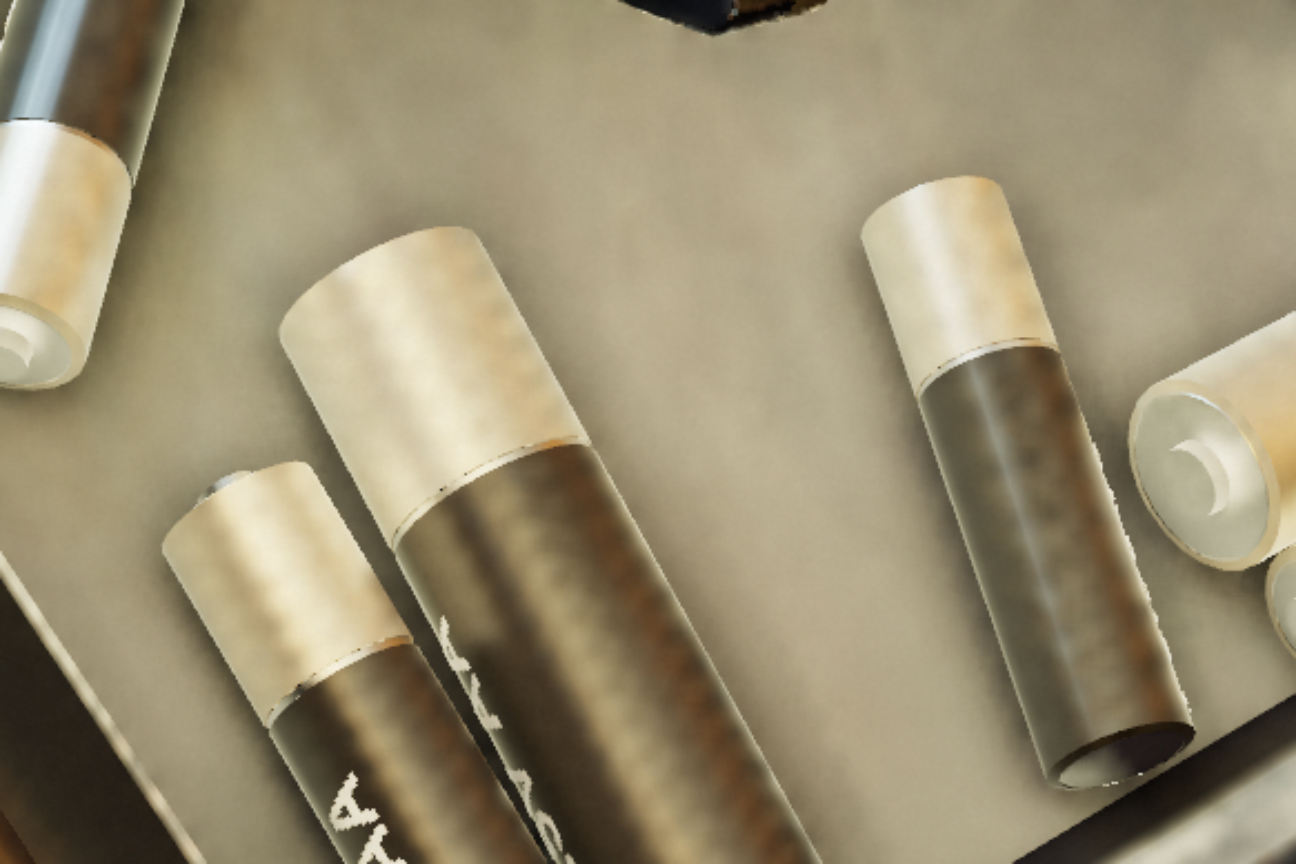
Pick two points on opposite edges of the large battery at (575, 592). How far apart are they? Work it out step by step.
Actual span ≈ 1.4 cm
Opposite edges: (449, 662), (650, 551)
Apparent span = √((650 − 449)² + (662 − 551)²) = 230 px
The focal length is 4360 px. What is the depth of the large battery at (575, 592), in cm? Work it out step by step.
Distance = focal length × actual span / apparent span = 4360 × 1.4 / 230 = 26.5 cm
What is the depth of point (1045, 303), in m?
0.308
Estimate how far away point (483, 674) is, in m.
0.264
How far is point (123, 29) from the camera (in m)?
0.274
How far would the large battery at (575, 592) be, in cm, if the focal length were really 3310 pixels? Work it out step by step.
Distance = focal length × actual span / apparent span = 3310 × 1.4 / 230 = 20.1 cm
